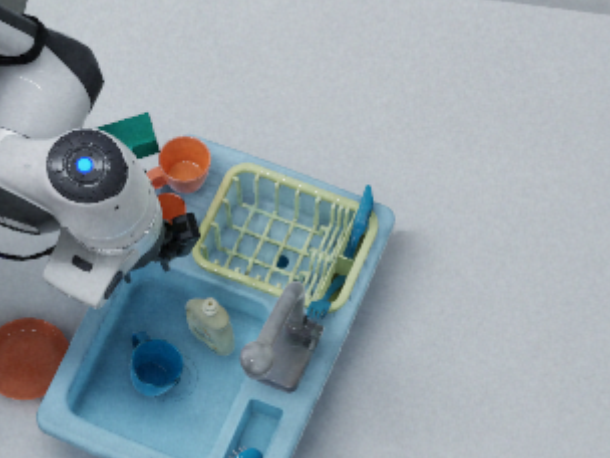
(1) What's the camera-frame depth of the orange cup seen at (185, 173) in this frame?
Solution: Approximately 2.18 m.
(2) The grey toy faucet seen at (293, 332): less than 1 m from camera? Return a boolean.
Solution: False
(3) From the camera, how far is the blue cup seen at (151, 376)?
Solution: Approximately 2.14 m.
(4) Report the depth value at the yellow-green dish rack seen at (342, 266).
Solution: Approximately 2.16 m.
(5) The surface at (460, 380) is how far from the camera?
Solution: Approximately 2.19 m.
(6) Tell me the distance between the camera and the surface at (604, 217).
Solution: Approximately 2.29 m.
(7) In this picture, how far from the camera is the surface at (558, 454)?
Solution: Approximately 2.15 m.
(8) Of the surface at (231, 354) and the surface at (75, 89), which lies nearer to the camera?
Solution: The surface at (75, 89).
